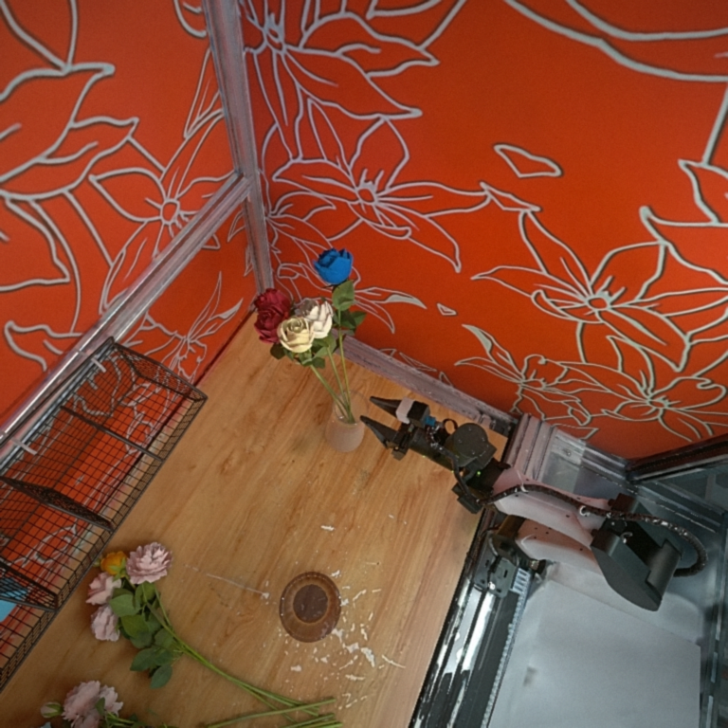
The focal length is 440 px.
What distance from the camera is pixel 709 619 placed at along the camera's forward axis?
93.7cm

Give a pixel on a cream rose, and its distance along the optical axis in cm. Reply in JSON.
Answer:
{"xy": [300, 337], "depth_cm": 58.6}

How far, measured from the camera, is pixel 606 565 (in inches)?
22.61

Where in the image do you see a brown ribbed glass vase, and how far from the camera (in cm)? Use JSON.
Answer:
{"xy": [310, 599], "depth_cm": 86.2}

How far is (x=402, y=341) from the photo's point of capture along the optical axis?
1.076 meters

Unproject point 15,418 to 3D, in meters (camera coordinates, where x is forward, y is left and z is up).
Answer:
(0.568, 0.454, -0.071)

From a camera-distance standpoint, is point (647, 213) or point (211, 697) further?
point (211, 697)

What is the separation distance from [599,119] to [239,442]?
2.825ft

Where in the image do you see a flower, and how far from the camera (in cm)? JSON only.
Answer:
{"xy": [332, 268], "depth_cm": 63.2}

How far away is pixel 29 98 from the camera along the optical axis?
41.3 centimetres

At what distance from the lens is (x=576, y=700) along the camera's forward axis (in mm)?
845

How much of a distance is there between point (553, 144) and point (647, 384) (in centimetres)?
49.7

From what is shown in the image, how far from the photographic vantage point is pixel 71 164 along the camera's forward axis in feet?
1.590

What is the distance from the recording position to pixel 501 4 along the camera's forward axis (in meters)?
0.432

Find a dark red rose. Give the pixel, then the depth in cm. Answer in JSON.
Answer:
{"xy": [259, 302], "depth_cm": 64.4}

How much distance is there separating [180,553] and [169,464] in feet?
0.608

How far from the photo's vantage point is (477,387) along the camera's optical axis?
1094 mm

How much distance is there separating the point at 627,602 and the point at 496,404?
0.502m

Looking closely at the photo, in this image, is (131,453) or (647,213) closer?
(647,213)

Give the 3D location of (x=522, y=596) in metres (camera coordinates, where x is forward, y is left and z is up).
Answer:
(0.921, -0.335, -0.492)

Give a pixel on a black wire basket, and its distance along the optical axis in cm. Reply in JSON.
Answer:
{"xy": [64, 500], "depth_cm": 62.8}
